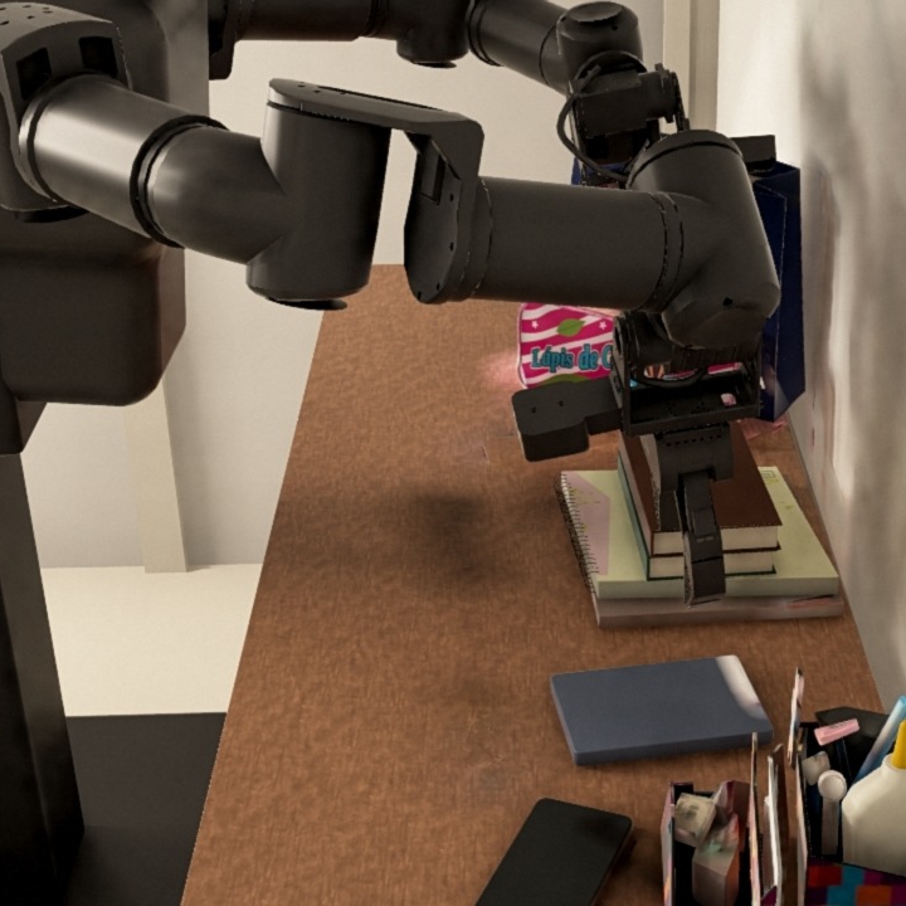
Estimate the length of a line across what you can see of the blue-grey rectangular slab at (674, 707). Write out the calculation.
Physical size: about 15.1 cm
Edge pixels: (561, 721), (758, 698)
Size in the image = sqrt((758 - 561)^2 + (721 - 698)^2) = 198 px
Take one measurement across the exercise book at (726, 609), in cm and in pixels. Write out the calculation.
Physical size: about 20.4 cm
Edge pixels: (595, 610), (844, 609)
Size in the image = sqrt((844 - 595)^2 + (610 - 609)^2) = 249 px
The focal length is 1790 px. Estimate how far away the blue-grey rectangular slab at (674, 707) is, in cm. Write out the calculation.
Depth = focal length * physical size / size in the image = 1790 * 15.1 / 198 = 136.5 cm
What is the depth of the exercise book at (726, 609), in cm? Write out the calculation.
Depth = focal length * physical size / size in the image = 1790 * 20.4 / 249 = 146.7 cm
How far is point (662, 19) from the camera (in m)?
2.637
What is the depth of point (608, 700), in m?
1.362
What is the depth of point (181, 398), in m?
2.947
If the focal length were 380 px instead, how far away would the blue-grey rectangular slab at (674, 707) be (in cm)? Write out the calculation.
Depth = focal length * physical size / size in the image = 380 * 15.1 / 198 = 29.0 cm
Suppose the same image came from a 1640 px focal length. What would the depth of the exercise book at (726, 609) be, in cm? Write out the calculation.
Depth = focal length * physical size / size in the image = 1640 * 20.4 / 249 = 134.4 cm
